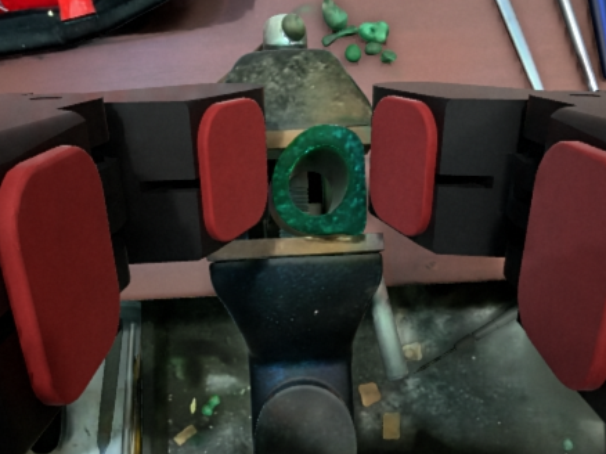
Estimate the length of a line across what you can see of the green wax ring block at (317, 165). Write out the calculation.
Actual size: about 3.5 cm
Opposite edges: (317, 124), (317, 236)
Size in the image = 236 - 124 = 112 px
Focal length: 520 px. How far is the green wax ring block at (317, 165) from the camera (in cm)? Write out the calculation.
Distance = focal length * actual size / size in the image = 520 * 3.5 / 112 = 16.2 cm
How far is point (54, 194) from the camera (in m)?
0.068
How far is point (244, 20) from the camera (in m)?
0.287
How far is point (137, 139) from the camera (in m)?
0.113
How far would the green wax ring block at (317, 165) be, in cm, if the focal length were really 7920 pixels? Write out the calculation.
Distance = focal length * actual size / size in the image = 7920 * 3.5 / 112 = 247.5 cm
